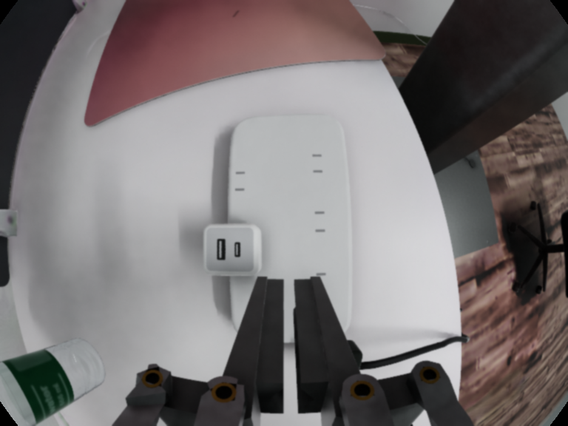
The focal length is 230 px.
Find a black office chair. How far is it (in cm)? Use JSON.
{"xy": [543, 251], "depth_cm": 78.5}
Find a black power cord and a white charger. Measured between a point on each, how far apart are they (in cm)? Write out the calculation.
Black power cord: pixel (381, 362), depth ≈ 13.3 cm
White charger: pixel (237, 257), depth ≈ 13.5 cm
Difference across the image ≈ 12.5 cm
Depth difference = 13.5 - 13.3 = 0.2 cm
Straight-line distance = √(difference across the image² + depth difference²) = √(12.5² + 0.2²) = 12.5 cm
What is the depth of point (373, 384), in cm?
4.4
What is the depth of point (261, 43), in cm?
22.4
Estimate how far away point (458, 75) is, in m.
0.196
